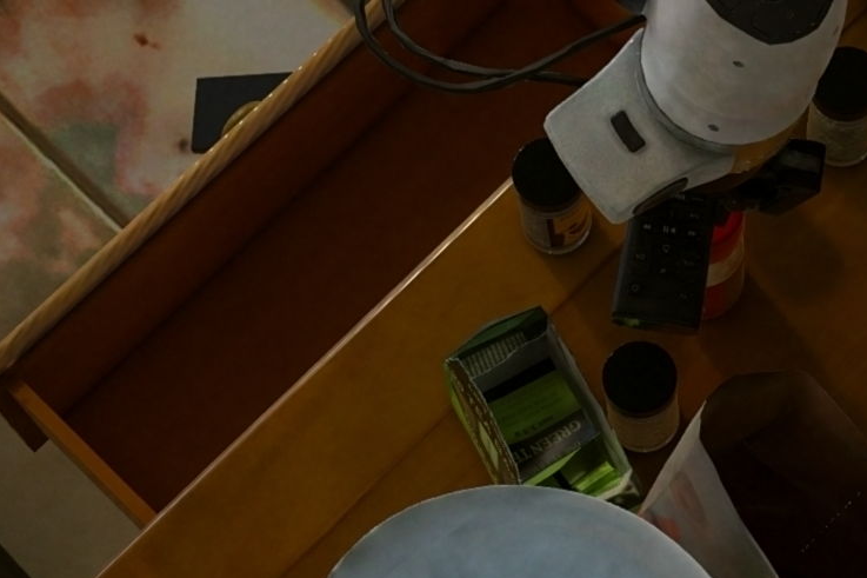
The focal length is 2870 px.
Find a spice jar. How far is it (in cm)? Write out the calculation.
Pixel: (571, 226)
Endpoints: (522, 225), (591, 222)
Apparent span = √((591 - 522)² + (225 - 222)²) = 69 px
True span ≈ 4.5 cm
Distance from the camera = focal length × true span / apparent span = 2870 × 4.5 / 69 = 187.2 cm
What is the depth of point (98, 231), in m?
2.767
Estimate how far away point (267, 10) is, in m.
2.827
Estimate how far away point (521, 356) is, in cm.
176.0
